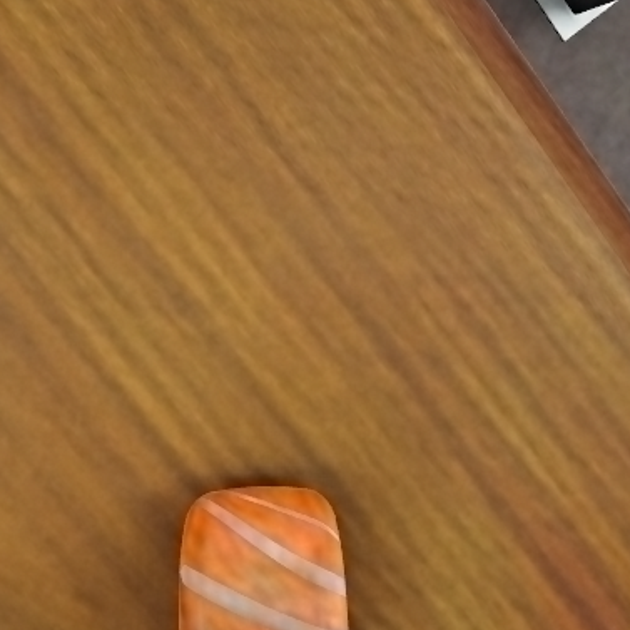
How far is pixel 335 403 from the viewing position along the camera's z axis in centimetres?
20.5

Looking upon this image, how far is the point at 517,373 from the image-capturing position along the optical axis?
0.675 feet

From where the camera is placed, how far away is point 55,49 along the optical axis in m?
0.191

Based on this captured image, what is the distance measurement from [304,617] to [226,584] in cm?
1.5

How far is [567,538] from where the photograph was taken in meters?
0.212

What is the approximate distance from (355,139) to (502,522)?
0.079 m

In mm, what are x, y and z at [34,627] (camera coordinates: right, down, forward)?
(-56, 63, 209)

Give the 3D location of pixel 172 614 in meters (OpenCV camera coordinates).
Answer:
(-0.028, 0.060, 0.210)

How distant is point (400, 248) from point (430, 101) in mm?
27

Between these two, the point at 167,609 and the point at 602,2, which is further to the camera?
the point at 602,2

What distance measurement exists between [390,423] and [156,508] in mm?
49

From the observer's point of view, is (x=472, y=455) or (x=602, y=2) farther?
(x=602, y=2)

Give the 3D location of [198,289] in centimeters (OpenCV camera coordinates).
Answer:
(-2.2, -0.5, 20.0)

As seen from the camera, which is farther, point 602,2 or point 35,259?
point 602,2

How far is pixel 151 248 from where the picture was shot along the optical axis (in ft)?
0.649

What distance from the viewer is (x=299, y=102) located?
195 mm

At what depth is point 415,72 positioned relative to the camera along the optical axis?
0.195 meters

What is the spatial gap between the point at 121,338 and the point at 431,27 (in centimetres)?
7.9

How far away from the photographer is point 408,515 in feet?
0.687

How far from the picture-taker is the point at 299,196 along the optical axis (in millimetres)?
198

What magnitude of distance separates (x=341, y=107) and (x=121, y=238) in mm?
46
